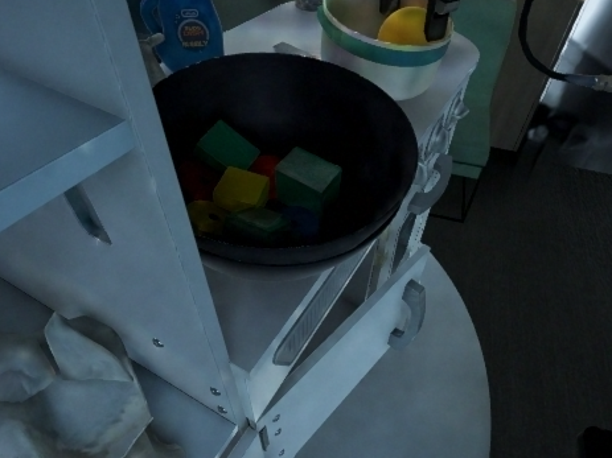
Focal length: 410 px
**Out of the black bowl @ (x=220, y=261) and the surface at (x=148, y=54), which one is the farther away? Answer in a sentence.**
Between the black bowl @ (x=220, y=261) and the surface at (x=148, y=54), the greater distance from the camera belongs to the surface at (x=148, y=54).

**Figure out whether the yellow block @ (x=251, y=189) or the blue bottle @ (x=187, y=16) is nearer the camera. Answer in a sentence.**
Of the blue bottle @ (x=187, y=16) and the yellow block @ (x=251, y=189), the camera is closer to the yellow block.

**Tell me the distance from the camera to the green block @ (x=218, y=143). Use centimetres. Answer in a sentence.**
Relative to the camera, the green block @ (x=218, y=143) sits at a depth of 28.9 cm.

